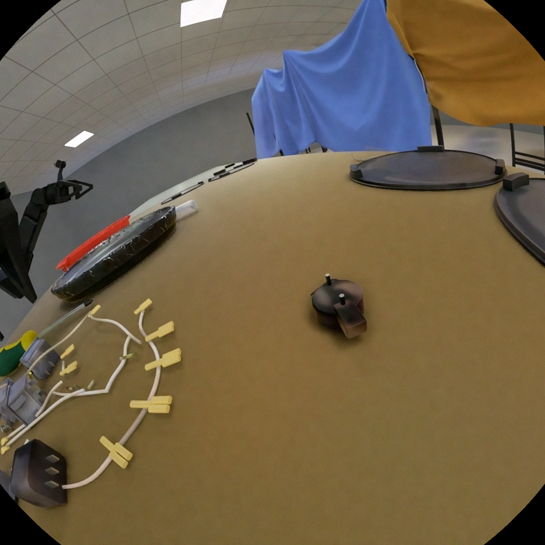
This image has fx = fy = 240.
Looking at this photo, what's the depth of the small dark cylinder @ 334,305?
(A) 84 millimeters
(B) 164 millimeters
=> (A) 84 millimeters
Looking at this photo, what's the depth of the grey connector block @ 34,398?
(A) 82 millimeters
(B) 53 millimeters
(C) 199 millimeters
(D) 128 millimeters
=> (A) 82 millimeters
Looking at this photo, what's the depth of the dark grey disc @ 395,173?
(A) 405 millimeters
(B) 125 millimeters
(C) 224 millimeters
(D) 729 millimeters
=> (C) 224 millimeters
